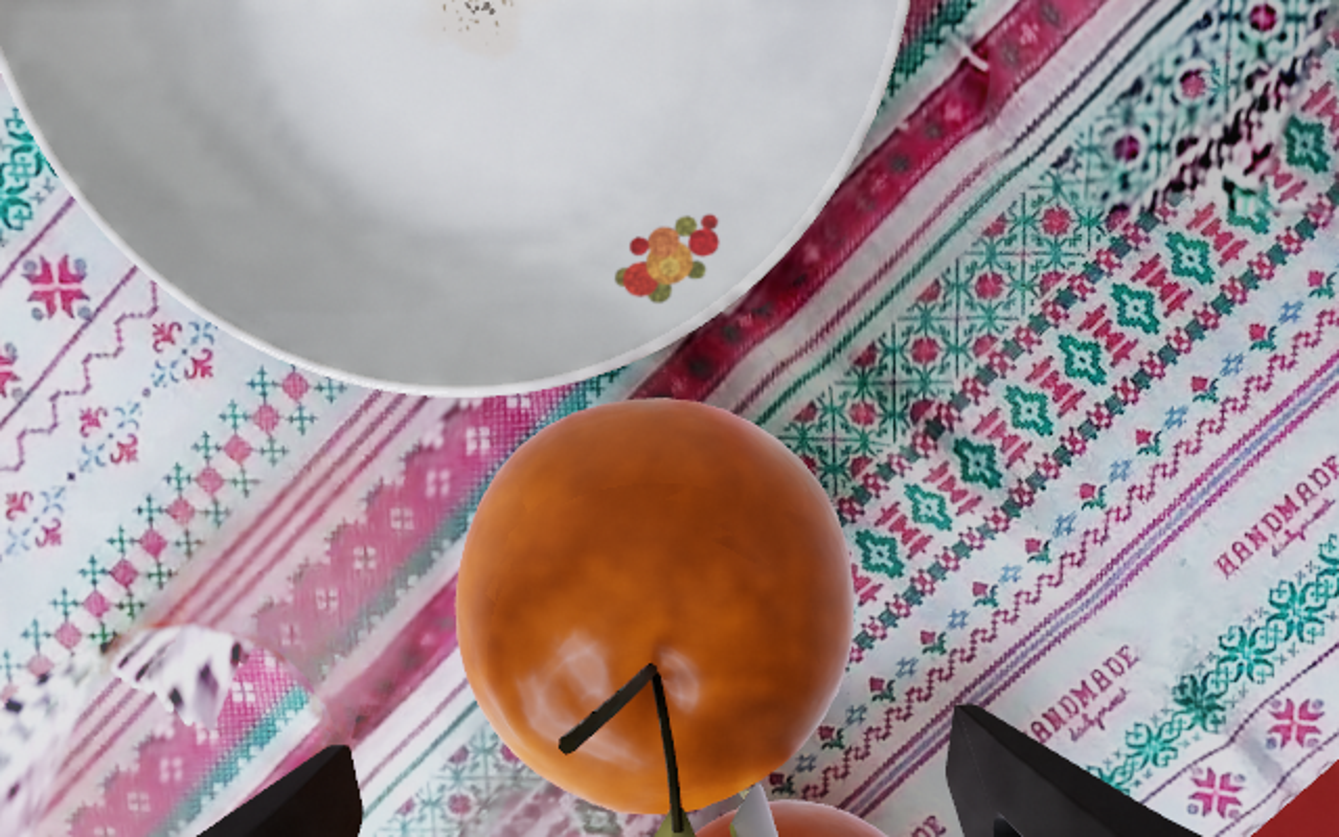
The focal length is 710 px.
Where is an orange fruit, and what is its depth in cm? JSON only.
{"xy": [685, 566], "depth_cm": 10.7}
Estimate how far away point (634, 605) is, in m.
0.106
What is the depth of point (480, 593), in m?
0.118
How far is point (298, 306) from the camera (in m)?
0.150
